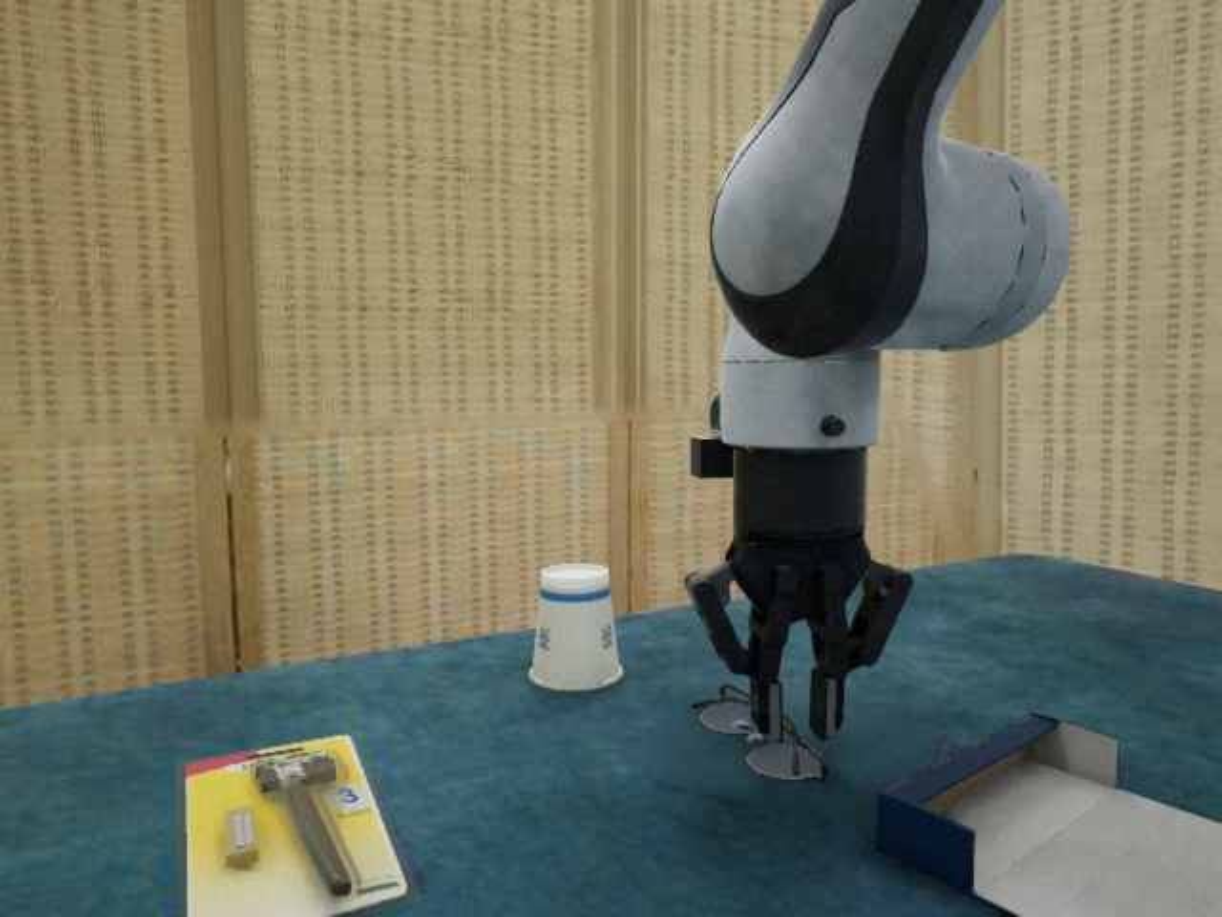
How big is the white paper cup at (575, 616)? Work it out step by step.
True size ≈ 10.2 cm
Edges: (575, 564), (575, 691)
Apparent size = 691 − 564 = 127 px
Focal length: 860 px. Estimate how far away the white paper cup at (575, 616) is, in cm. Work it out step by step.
Depth = focal length × true size / apparent size = 860 × 10.2 / 127 = 69.1 cm
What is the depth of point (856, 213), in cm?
31.1
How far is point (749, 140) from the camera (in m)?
0.353
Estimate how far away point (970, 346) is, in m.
0.412
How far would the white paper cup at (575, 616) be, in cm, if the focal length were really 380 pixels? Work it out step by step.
Depth = focal length × true size / apparent size = 380 × 10.2 / 127 = 30.5 cm
